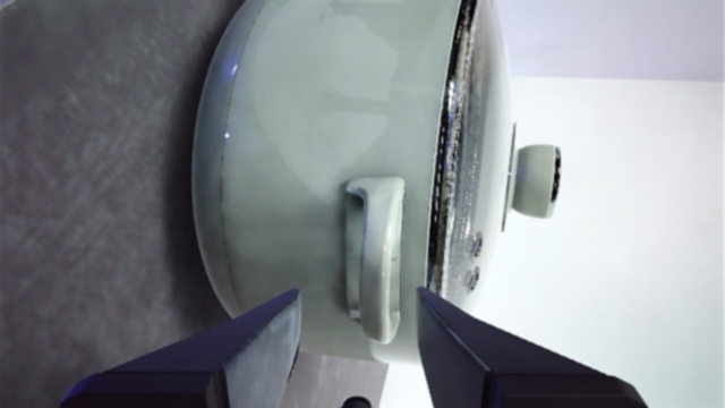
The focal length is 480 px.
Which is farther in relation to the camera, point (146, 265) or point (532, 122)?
point (532, 122)

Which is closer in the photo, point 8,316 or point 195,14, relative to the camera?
point 8,316

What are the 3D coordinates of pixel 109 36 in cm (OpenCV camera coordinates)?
(-10.3, -6.8, 19.5)

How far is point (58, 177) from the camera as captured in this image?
17.9 cm

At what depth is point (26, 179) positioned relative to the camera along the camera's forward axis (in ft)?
0.548

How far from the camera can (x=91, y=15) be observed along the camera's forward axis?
0.185 metres

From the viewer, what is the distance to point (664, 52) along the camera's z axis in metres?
1.328

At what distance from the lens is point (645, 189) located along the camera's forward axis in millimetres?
1093

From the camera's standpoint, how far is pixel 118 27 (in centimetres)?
19.9

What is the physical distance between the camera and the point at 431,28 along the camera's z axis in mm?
212

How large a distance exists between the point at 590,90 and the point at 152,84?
1.424m

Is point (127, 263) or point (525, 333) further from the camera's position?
point (525, 333)

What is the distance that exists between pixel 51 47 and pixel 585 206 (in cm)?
109.8

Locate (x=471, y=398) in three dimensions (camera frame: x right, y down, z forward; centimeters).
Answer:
(2.3, 4.1, 10.1)

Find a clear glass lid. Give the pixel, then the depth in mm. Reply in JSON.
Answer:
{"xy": [499, 185], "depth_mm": 247}

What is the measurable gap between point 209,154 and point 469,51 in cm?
12.5

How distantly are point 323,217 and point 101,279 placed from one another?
9.8cm

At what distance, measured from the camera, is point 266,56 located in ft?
0.718
